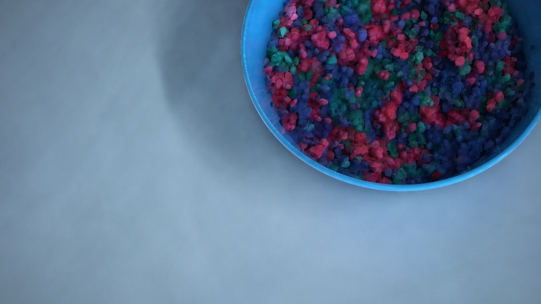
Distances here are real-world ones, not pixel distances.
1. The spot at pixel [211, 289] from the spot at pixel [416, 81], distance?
16.5 centimetres.
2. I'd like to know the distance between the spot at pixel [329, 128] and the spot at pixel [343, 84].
2.7 centimetres.
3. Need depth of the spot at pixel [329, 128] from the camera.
102.6 centimetres.
